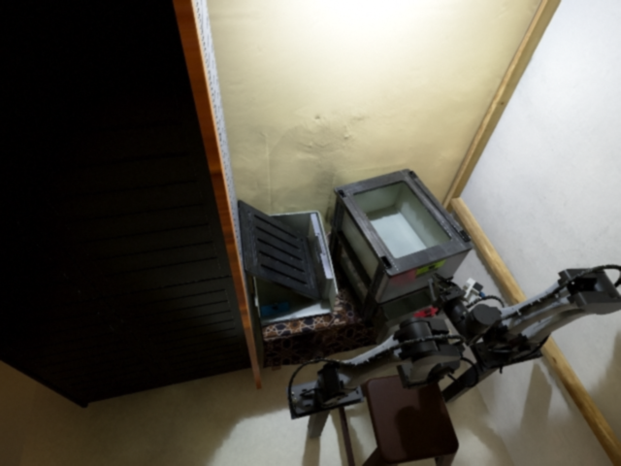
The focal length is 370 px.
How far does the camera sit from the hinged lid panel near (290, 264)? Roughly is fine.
It's roughly 1.3 meters from the lens.
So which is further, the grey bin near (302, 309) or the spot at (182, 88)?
the grey bin near (302, 309)
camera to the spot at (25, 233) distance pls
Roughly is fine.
The depth is 0.7 meters.
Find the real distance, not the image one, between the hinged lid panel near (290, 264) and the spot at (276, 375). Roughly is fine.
Close to 0.6 meters.
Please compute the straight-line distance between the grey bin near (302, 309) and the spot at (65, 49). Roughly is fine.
Around 1.1 meters.
